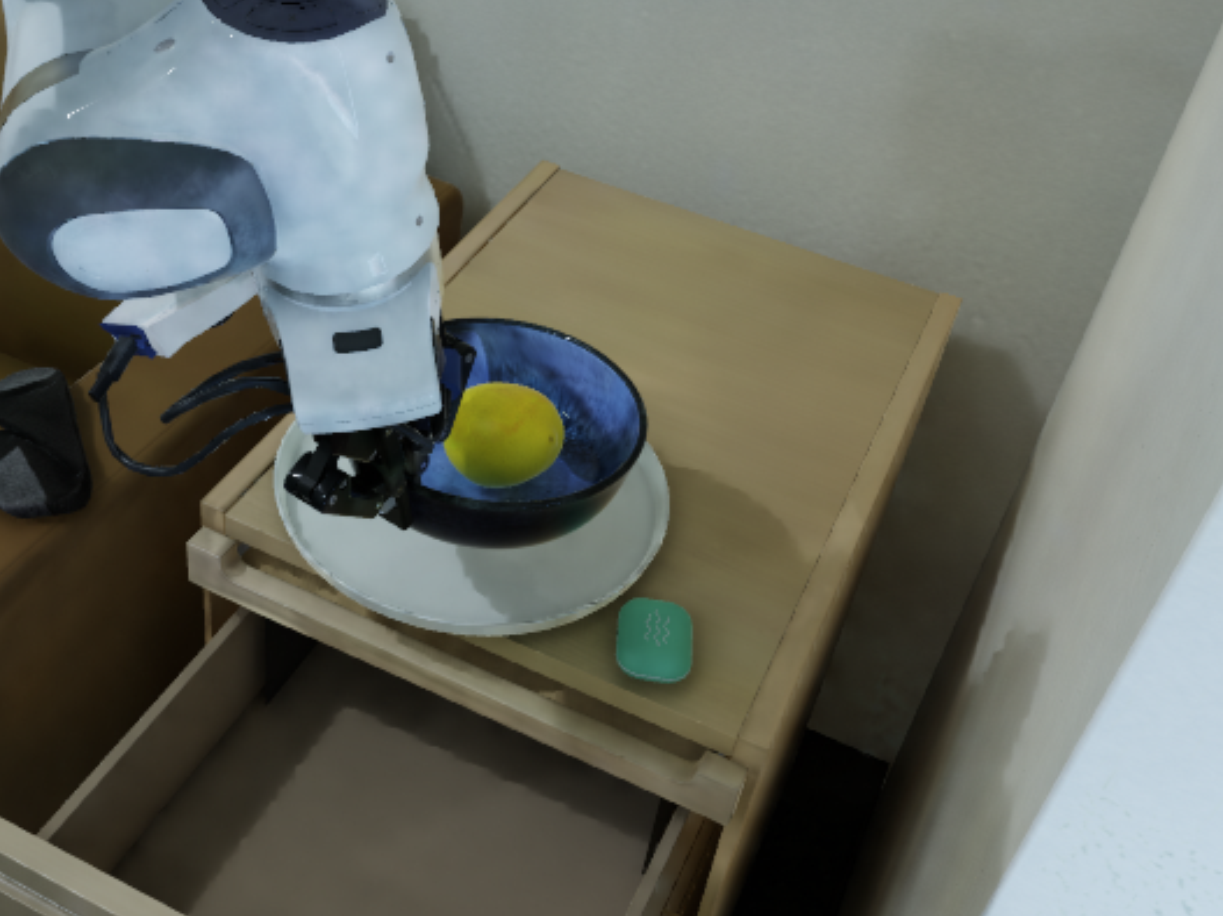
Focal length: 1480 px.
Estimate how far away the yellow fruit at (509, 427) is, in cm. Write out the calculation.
Actual span ≈ 6.5 cm
Edge pixels: (487, 487), (525, 386)
Apparent span = √((525 − 487)² + (487 − 386)²) = 108 px
Depth = focal length × actual span ÷ apparent span = 1480 × 6.5 ÷ 108 = 89.1 cm
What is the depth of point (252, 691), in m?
1.066
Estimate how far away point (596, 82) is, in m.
1.343
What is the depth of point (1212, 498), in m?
0.414
